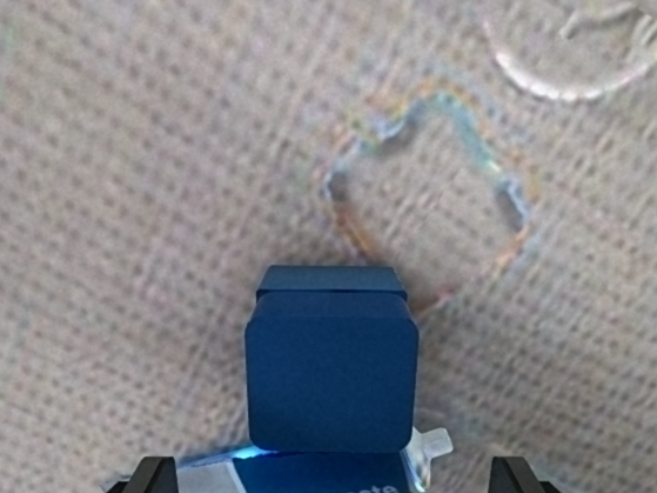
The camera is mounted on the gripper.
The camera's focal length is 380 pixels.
**For this photo, is the spot at pixel (535,457) or the spot at pixel (349,5) closer to the camera?**
The spot at pixel (349,5) is closest.

**Say how much deeper the spot at pixel (229,445) sits than the spot at pixel (294,251).**
Close to 0.031 metres.

**I want the one farther from the camera, the blue box at (299,365) or the spot at pixel (230,361).**
The spot at pixel (230,361) is the more distant one.

